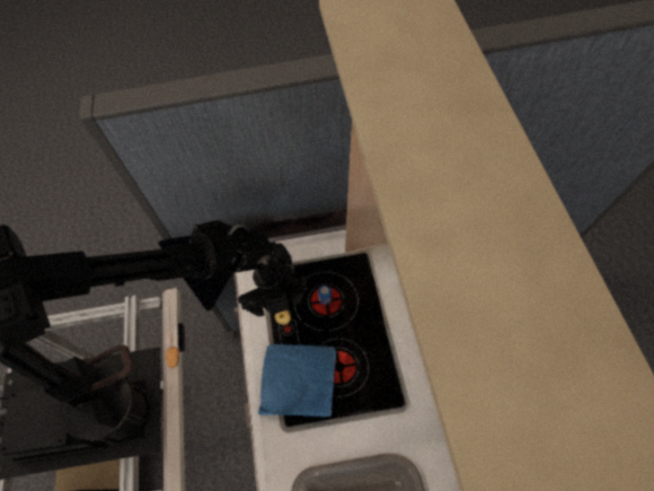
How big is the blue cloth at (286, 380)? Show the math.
True size ≈ 11.2 cm
Endpoints: (261, 379), (333, 382)
Size in the image = √((333 − 261)² + (382 − 379)²) = 72 px
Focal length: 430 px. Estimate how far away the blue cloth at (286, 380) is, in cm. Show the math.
Depth = focal length × true size ÷ size in the image = 430 × 11.2 ÷ 72 = 66.9 cm
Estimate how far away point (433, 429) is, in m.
0.619
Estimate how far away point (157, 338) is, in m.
1.397
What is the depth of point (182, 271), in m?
0.440
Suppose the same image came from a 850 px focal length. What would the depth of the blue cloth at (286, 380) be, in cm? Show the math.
Depth = focal length × true size ÷ size in the image = 850 × 11.2 ÷ 72 = 132.2 cm
